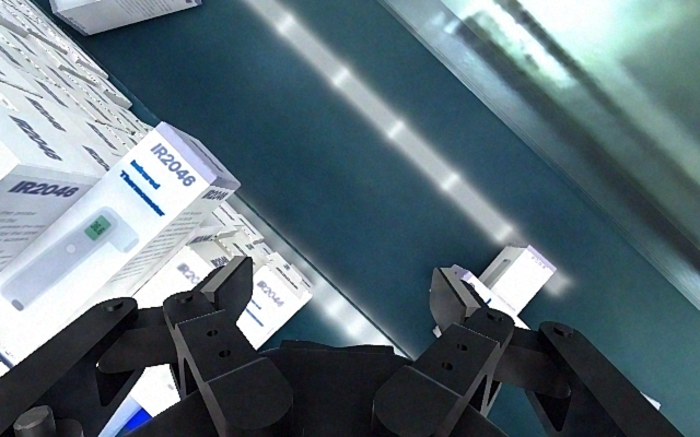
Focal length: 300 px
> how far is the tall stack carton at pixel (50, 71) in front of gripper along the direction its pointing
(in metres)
approximately 0.179 metres
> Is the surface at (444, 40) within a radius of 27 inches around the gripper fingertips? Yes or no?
yes
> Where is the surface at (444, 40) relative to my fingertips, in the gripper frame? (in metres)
right by 0.135 metres; up by 0.201 metres; forward by 0.337 metres
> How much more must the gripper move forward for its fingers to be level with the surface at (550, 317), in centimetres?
approximately 25.3 centimetres
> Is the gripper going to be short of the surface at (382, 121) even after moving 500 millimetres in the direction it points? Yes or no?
no
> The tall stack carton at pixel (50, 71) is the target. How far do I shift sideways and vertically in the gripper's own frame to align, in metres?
left by 0.287 metres; up by 0.129 metres
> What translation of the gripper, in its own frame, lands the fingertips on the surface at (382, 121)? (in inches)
right by 1.9 inches; up by 3.6 inches; forward by 12.5 inches
